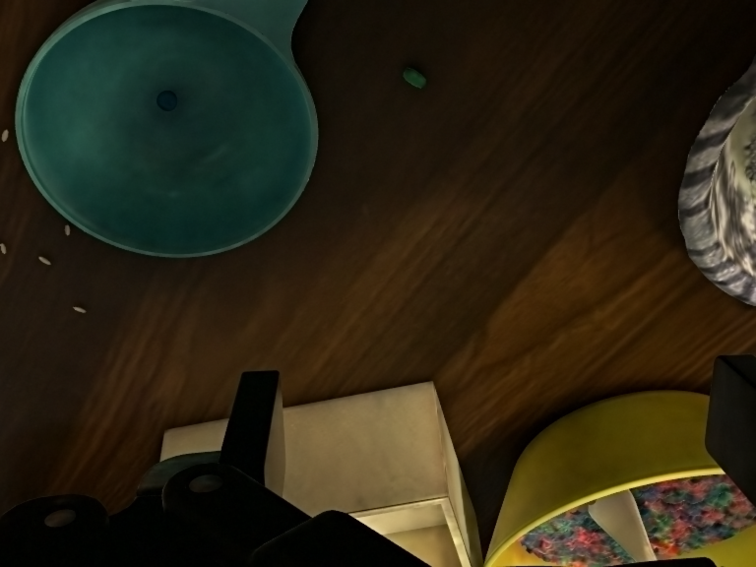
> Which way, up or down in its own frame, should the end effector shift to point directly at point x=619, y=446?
Down
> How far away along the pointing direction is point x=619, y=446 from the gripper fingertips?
Approximately 0.147 m
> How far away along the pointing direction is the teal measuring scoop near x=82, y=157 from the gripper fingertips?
Approximately 0.098 m
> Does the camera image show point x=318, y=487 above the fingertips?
No
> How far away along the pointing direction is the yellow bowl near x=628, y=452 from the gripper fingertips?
Approximately 0.141 m
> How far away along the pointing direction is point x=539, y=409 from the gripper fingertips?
Approximately 0.198 m
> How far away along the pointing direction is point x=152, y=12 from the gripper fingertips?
Approximately 0.094 m
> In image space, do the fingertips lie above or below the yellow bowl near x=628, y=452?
Above
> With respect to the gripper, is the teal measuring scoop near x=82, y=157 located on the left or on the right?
Left
